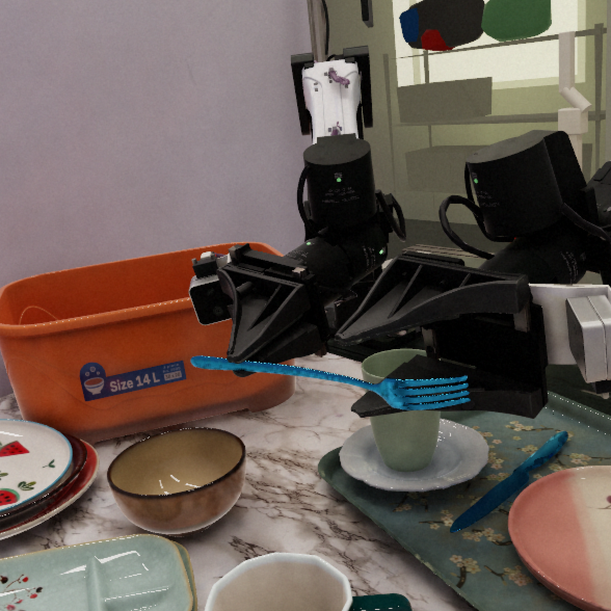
more distant of the light green rectangular plate at (62, 607) / the brown bowl = brown bowl
the blue fork at (396, 395) → the brown bowl at (185, 463) length (centimetres) = 35.6
Distance (the light green rectangular plate at (62, 607), the light blue scalloped plate at (463, 459)) (centimetres) = 38.8
width of the brown bowl in scene (centimetres) = 12.2
